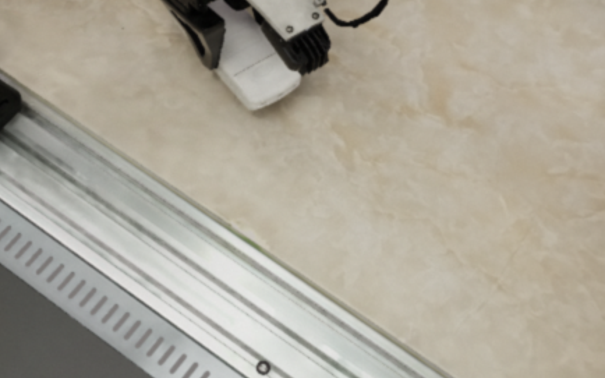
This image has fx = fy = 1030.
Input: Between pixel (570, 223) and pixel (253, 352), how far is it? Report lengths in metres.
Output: approximately 0.281 m
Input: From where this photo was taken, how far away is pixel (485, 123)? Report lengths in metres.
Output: approximately 0.886 m
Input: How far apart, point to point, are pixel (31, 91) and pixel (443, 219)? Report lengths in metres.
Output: approximately 0.364 m
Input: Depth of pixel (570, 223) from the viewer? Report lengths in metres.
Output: approximately 0.847 m
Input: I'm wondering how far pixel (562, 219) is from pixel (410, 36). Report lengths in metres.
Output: approximately 0.211 m
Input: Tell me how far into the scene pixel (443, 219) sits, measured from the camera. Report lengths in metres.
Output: approximately 0.840 m
